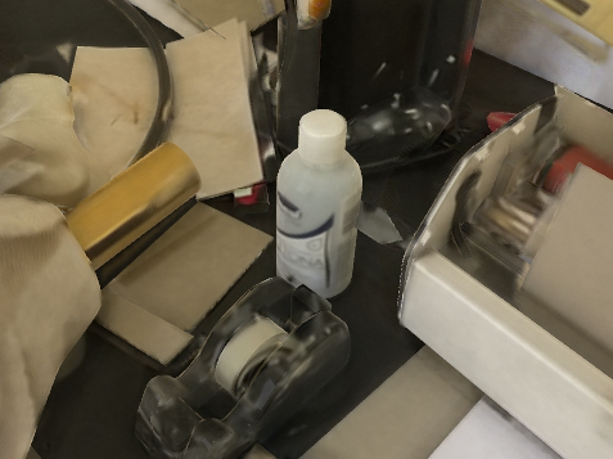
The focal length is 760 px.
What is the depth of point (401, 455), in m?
0.338
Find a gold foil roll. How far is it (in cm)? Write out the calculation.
Location: (99, 221)
Opposite edges: (114, 177), (151, 227)
Apparent size = √((151 − 114)² + (227 − 177)²) = 62 px
Real size ≈ 3.3 cm
Distance = focal length × real size / apparent size = 760 × 3.3 / 62 = 40.5 cm
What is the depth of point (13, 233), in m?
0.319
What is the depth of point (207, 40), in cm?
56.6
